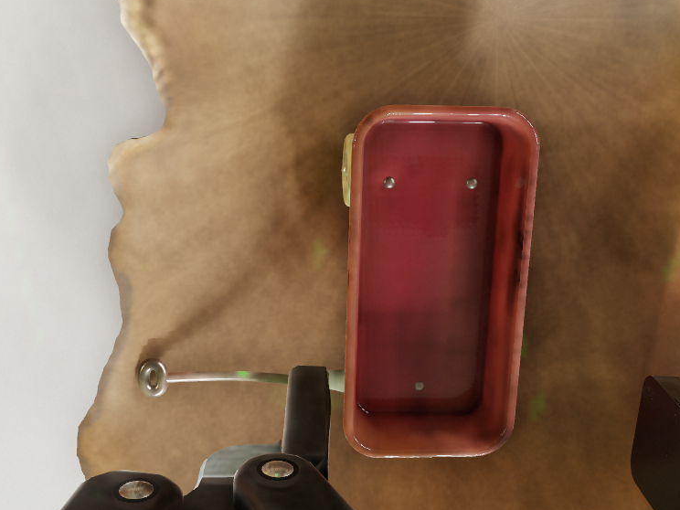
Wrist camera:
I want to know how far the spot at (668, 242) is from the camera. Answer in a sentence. Seen from the camera, the spot at (668, 242) lies at a depth of 26.6 cm.
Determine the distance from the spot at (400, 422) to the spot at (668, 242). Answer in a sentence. The actual distance between the spot at (400, 422) and the spot at (668, 242) is close to 9.9 cm.
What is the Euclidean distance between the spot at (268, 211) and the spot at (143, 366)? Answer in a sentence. A straight line from the spot at (268, 211) to the spot at (143, 366) would be 6.0 cm long.
